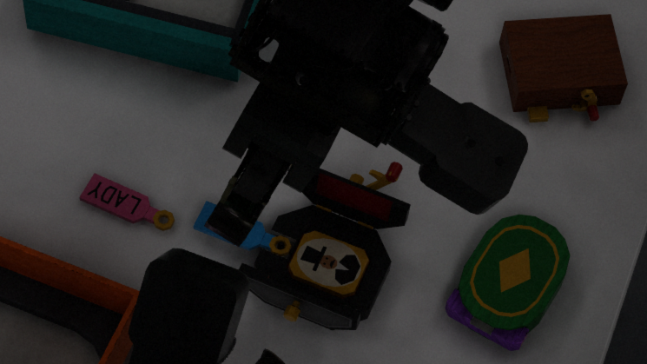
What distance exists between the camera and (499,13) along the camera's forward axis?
1319 millimetres

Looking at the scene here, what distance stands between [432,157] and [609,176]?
29.9 centimetres

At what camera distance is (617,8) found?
1.328 metres

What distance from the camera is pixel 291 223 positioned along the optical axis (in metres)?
1.201

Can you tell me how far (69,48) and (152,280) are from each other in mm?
456

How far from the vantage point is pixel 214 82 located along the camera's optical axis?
127.4 centimetres

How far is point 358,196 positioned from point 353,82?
0.183 metres

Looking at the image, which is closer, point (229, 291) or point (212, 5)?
point (229, 291)

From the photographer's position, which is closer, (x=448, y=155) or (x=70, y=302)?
(x=448, y=155)

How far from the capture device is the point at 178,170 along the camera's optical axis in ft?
4.050

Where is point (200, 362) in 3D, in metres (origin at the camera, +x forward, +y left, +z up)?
(0.862, 0.061, -0.089)

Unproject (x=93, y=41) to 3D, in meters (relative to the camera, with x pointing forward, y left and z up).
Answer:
(1.271, 0.167, 0.102)

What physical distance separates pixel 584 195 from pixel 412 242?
5.13 inches

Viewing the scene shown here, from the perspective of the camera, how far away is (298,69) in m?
1.006

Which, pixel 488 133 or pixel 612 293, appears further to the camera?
pixel 612 293

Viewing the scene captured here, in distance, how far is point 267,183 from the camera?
40.62 inches

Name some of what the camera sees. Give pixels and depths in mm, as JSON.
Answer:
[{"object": "brown case", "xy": [555, 76], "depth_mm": 1259}, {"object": "man portrait", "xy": [321, 270], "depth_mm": 1181}, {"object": "man tag", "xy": [260, 240], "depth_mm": 1194}, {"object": "black case", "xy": [276, 273], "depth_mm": 1181}, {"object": "green case", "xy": [515, 293], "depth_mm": 1177}, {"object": "lady tag", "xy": [121, 206], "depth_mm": 1212}]

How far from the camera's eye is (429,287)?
1199 millimetres
